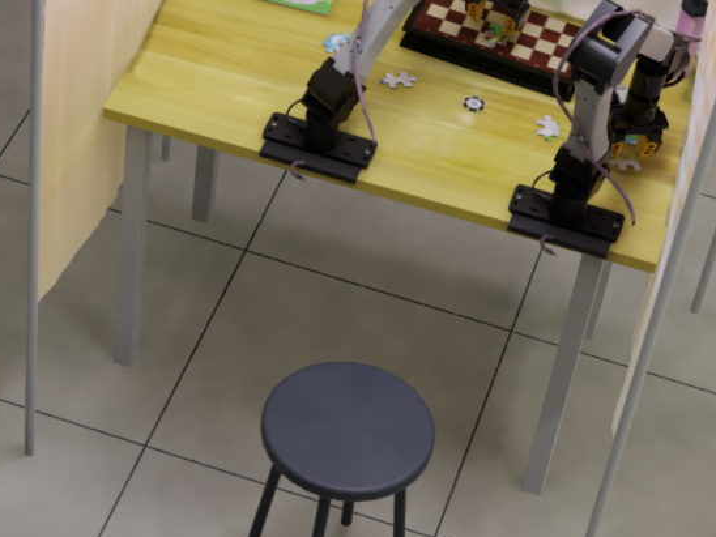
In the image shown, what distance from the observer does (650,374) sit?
4.778m

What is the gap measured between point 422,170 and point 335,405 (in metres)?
0.447

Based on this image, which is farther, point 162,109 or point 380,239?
point 380,239

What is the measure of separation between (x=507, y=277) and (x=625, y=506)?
652mm

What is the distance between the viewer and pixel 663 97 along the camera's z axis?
426.2 centimetres

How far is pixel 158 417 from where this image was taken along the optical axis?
4.538 meters

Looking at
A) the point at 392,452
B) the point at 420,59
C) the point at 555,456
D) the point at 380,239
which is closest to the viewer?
the point at 392,452

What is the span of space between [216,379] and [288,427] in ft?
2.258

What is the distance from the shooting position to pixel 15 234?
4854mm

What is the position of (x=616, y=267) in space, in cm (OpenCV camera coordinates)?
(56.8, -0.3, 499.6)

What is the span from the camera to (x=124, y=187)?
428.1 cm

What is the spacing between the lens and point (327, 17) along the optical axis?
169.91 inches

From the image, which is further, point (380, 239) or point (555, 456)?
point (380, 239)

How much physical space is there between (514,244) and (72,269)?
0.974 m

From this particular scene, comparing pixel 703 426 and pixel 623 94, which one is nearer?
pixel 623 94

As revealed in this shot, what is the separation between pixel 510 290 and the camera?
4.907 meters

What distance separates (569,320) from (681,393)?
674mm

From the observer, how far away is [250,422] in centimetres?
455.6

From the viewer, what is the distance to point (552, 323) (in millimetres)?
4851

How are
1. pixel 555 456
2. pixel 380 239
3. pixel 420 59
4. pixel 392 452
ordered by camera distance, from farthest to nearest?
pixel 380 239 > pixel 555 456 > pixel 420 59 > pixel 392 452

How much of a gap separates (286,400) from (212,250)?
943mm

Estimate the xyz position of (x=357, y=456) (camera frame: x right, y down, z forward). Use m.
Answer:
(-0.001, 0.326, 3.933)

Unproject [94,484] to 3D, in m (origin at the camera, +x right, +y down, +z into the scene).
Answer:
(-0.511, 0.419, 4.399)
